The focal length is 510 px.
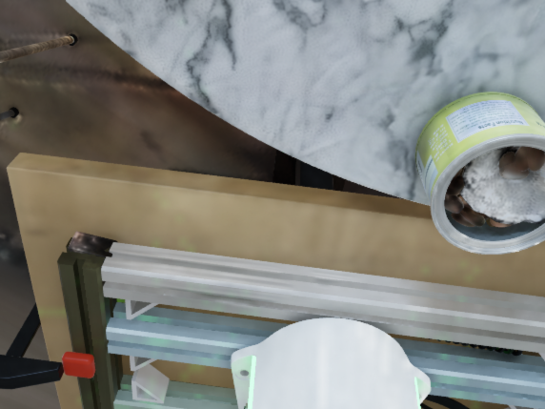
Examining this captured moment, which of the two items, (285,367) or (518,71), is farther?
(285,367)

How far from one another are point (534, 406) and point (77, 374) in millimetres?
450

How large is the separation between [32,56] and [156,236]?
85.8cm

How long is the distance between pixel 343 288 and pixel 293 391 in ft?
0.318

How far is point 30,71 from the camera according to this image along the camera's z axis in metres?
1.133

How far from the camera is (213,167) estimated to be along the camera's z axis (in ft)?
4.117

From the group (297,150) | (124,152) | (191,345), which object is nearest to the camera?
(297,150)

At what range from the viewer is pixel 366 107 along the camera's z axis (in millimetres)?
345

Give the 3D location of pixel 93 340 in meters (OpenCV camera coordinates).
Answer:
(-0.174, 0.132, 0.490)

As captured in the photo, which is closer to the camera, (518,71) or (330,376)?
(518,71)

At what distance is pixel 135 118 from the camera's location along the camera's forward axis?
118.8 cm

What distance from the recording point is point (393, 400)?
41.5 cm

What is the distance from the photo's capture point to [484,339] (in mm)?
457

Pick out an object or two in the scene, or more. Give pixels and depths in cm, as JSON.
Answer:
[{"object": "yellow-green tub", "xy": [451, 143], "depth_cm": 31.0}]

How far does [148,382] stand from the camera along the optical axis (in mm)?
547

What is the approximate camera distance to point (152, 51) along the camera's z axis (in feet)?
1.081

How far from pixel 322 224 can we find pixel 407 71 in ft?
0.518

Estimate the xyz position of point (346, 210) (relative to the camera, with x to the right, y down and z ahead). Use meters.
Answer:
(0.062, 0.005, 0.431)
